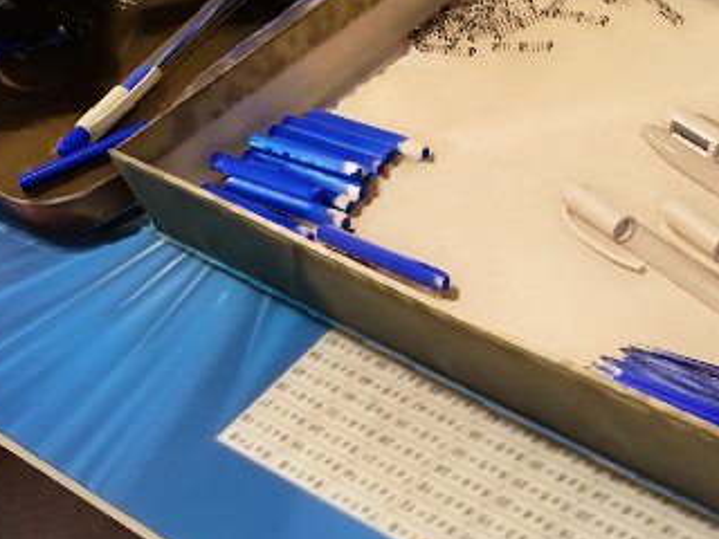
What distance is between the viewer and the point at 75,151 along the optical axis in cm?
60.1

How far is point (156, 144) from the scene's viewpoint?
55.0 centimetres

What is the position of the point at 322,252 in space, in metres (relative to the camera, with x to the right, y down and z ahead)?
(-0.011, -0.005, 0.470)

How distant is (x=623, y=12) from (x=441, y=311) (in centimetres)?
20.2

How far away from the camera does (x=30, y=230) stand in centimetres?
57.1

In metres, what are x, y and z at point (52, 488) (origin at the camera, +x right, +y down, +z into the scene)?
(-0.145, 0.104, 0.723)

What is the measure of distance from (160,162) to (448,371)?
0.500 ft

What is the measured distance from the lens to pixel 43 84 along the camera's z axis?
0.653 metres

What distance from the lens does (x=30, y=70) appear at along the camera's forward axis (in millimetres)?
664

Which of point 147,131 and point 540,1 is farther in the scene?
point 540,1

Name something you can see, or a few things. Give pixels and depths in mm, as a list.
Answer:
- small blue cylinder [356, 243]: 509 mm

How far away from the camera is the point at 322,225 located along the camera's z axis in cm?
52.1

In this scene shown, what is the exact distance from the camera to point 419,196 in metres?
0.532

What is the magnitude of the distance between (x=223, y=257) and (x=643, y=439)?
0.185 meters

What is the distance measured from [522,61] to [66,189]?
0.182 metres

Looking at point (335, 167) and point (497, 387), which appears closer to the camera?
point (497, 387)

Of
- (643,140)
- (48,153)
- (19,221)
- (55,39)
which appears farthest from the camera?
(55,39)

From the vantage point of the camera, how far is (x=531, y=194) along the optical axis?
0.517 metres
